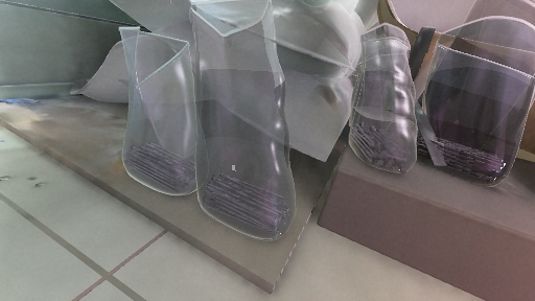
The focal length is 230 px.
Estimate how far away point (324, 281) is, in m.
0.181
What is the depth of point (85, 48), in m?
0.410
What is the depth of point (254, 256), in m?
0.177
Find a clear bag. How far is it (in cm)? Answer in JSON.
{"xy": [150, 102], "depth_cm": 20.2}
